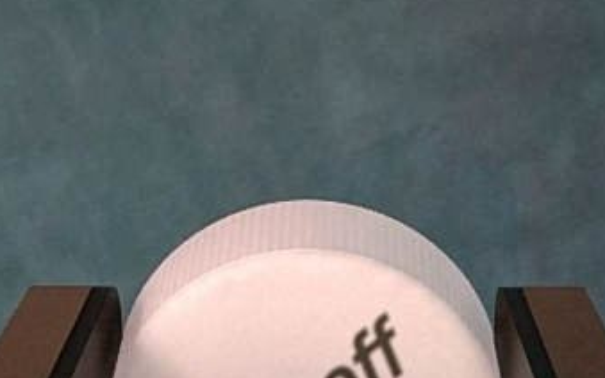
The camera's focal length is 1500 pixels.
What distance is there between the surface at (99, 355) and the surface at (284, 350)?
1.4 cm

Please report the distance between the lens and the surface at (420, 277).
11.6 cm

In this picture, how far from the camera is the surface at (336, 214)?
12.3 cm

Give the depth of the surface at (573, 341) relative to the camera.
10.8 cm

From where this photo was taken, how far away is the surface at (284, 350)?
11.6 cm

Find the distance between the surface at (336, 214) and the surface at (247, 332).
1.3 cm

What depth does the camera see the surface at (247, 332) at?
11.6 cm

I want to know how far the surface at (420, 277) is from the surface at (43, 350).
2.9 cm

